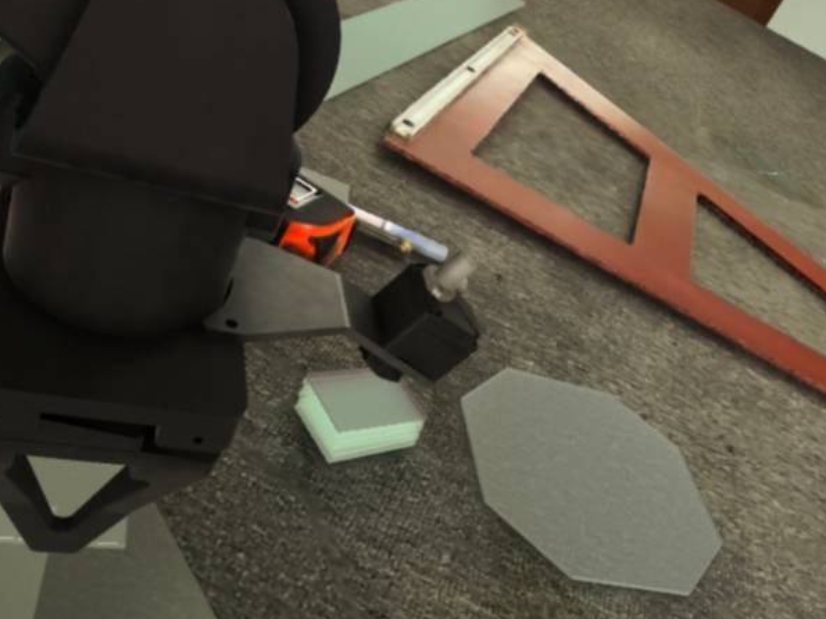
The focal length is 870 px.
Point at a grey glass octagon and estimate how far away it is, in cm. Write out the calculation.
Location: (646, 537)
Edge pixels: (480, 385), (699, 579)
Size in pixels = sqrt((699 - 480)^2 + (579 - 385)^2) = 293 px
Actual size: about 15.0 cm
Distance from the camera = focal length * actual size / size in pixels = 870 * 15.0 / 293 = 44.5 cm
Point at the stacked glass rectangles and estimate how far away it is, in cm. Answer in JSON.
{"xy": [360, 396], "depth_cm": 41.0}
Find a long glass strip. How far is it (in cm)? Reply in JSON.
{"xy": [439, 24], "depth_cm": 98.4}
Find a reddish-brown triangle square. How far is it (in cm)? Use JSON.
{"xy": [440, 129], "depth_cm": 72.5}
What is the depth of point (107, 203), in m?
0.191
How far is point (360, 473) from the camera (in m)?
0.399
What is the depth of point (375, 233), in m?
0.553
